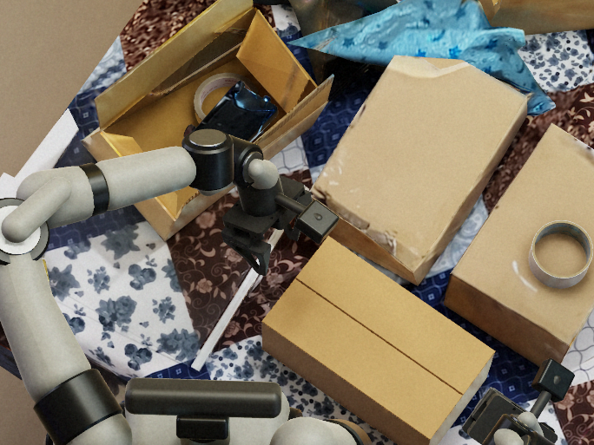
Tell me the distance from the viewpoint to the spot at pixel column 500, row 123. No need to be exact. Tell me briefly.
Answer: About 331 centimetres.
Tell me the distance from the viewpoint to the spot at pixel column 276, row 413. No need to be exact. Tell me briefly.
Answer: About 273 centimetres.
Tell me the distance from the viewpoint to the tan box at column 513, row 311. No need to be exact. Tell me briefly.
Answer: About 322 centimetres.
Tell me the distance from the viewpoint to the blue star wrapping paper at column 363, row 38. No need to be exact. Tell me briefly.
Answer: About 337 centimetres.
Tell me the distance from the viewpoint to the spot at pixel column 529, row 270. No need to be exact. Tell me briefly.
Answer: About 324 centimetres.
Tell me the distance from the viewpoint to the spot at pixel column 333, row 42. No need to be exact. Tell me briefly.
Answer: About 337 centimetres.
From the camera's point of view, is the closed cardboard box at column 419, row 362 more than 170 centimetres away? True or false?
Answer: True.
